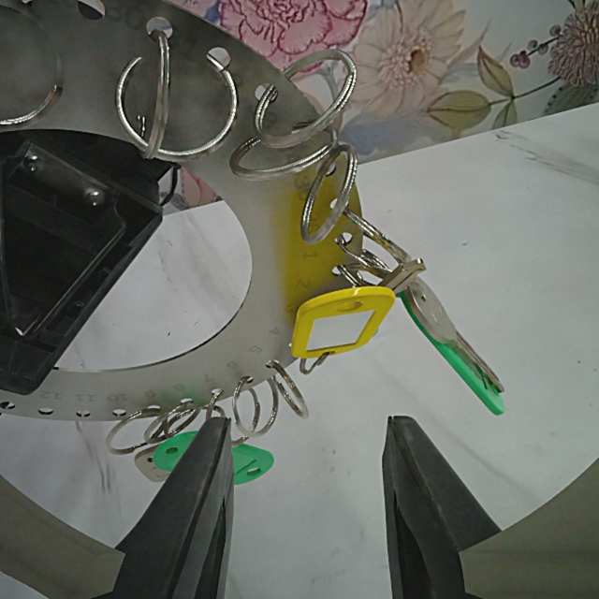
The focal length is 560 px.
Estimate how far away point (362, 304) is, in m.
0.121
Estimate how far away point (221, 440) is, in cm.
9.4
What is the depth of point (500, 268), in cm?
37.5
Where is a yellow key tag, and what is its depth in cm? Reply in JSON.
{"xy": [324, 314], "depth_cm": 12.2}
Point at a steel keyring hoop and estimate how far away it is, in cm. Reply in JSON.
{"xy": [297, 231], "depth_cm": 12.9}
